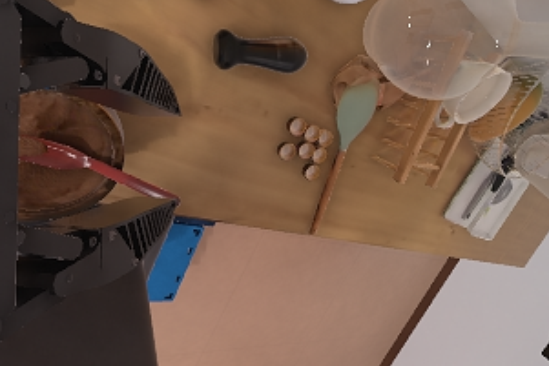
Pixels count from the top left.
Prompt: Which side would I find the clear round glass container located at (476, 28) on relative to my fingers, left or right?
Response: Right.

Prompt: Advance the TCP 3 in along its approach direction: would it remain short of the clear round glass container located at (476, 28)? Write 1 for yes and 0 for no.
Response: 1

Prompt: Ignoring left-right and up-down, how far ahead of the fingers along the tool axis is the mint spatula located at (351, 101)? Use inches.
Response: ~14.3 in.

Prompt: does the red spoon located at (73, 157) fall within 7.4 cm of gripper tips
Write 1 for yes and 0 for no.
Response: 0

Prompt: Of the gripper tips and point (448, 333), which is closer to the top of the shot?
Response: The gripper tips.

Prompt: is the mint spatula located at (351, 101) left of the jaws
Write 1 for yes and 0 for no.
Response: 0

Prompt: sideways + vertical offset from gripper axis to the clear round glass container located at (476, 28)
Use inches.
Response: 10.4 in to the right, 5.7 in up.

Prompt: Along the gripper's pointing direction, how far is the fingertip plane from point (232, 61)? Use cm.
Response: ~18.8 cm.

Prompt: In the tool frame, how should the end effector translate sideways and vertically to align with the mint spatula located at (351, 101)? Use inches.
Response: 5.5 in to the right, 3.7 in up.

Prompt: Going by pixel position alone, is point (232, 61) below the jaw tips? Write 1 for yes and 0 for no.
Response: 0.

